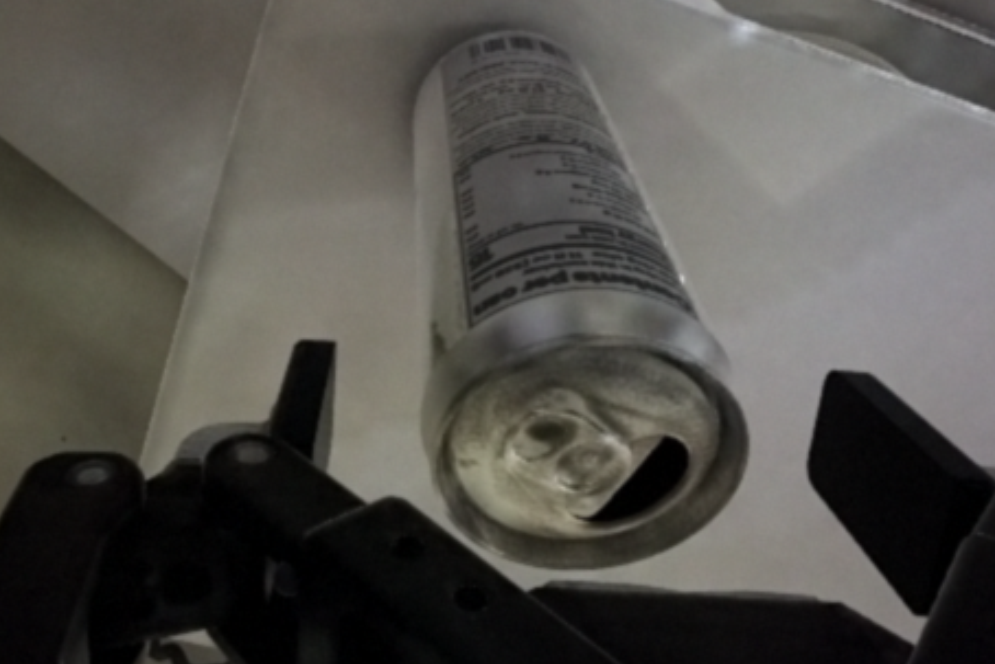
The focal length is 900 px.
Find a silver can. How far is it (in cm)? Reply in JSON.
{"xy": [538, 467], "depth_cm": 15.3}
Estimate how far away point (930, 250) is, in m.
0.310
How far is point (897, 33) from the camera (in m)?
0.525
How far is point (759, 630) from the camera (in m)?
0.090
